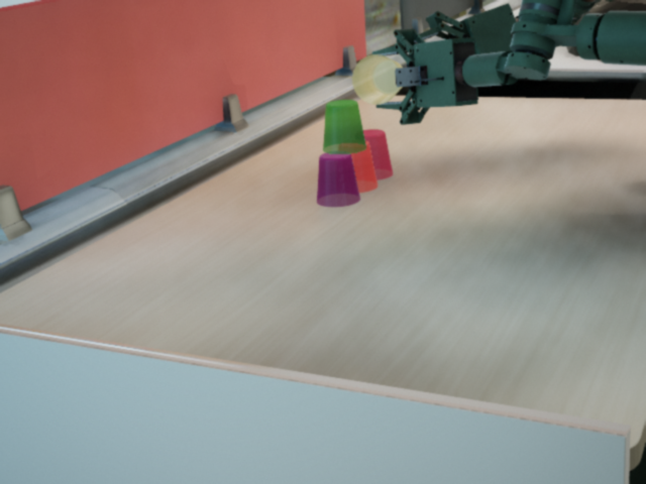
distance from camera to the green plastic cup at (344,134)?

1.62 metres

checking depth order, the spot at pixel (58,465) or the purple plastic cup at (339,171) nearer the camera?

the spot at pixel (58,465)

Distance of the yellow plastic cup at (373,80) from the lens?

1.55 metres

